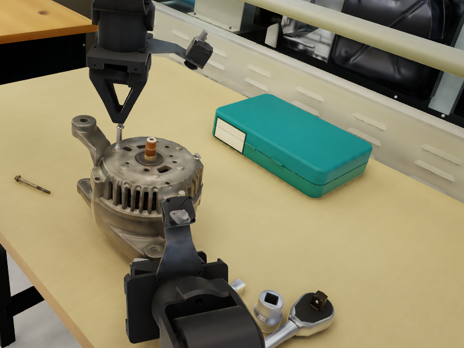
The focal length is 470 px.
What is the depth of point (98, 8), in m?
0.498
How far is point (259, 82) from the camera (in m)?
1.123
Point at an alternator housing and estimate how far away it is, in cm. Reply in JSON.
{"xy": [117, 167], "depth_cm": 55.0}
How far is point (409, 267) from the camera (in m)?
0.641
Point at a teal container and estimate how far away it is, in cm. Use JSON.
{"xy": [318, 151], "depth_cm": 77.5}
